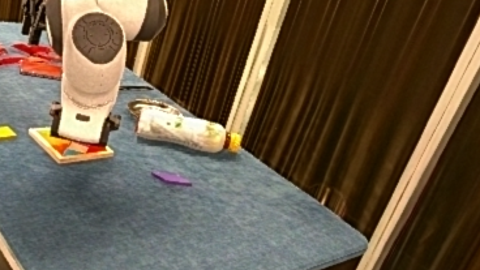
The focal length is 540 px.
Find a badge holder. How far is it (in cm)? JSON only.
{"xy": [37, 71], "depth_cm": 130.2}
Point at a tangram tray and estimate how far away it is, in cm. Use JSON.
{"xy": [91, 157], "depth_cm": 99.1}
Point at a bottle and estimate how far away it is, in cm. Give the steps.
Position in the image: (179, 133)
Opposite edges: (180, 144), (186, 117)
Apparent size = √((186 - 180)² + (144 - 117)²) = 28 px
True size ≈ 5.8 cm
Depth = focal length · true size / apparent size = 540 · 5.8 / 28 = 111.9 cm
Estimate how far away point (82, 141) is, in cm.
84.1
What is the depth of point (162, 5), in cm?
81.6
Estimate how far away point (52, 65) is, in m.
1.363
